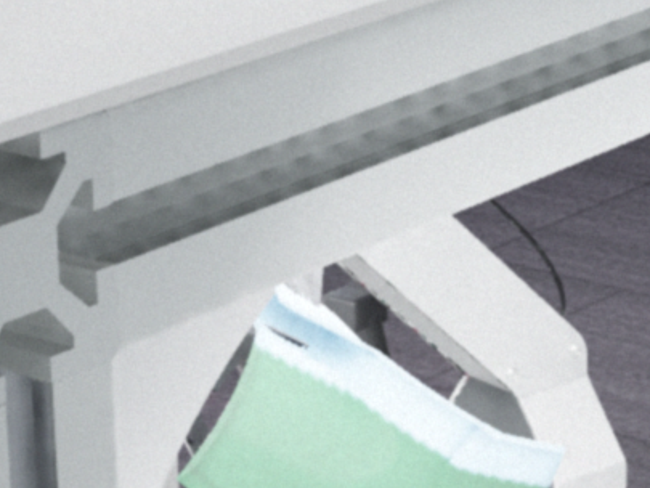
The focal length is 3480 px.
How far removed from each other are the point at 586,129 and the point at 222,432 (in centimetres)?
41.6

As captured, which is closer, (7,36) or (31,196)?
(31,196)

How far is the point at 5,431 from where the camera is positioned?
0.520 metres

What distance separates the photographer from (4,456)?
521mm

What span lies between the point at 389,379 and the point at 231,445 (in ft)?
0.178

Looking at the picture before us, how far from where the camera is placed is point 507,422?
1.356 meters

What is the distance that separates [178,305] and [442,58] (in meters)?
0.073

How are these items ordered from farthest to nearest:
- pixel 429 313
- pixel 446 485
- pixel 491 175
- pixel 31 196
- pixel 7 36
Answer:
pixel 429 313 → pixel 446 485 → pixel 491 175 → pixel 7 36 → pixel 31 196

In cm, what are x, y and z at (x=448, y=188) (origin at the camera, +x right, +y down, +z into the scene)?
(2.1, -1.0, 59.7)

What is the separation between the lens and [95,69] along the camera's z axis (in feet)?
1.754

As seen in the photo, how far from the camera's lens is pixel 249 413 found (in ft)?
3.388

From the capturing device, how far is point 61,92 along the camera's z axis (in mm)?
523

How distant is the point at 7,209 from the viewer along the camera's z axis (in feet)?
1.704

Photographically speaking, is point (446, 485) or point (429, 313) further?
point (429, 313)

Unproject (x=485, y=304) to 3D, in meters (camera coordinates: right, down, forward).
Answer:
(0.061, 0.023, 1.322)

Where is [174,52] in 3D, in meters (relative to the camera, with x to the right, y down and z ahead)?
(-0.024, -0.030, 0.544)

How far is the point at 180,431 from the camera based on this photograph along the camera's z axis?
0.558m

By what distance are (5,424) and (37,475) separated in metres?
0.017

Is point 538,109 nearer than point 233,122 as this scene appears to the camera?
No

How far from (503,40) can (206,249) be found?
8.1 centimetres

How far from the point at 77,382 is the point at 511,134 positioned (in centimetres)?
11.3

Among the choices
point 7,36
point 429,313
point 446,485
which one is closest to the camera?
point 7,36

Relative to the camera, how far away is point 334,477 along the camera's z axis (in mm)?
1050
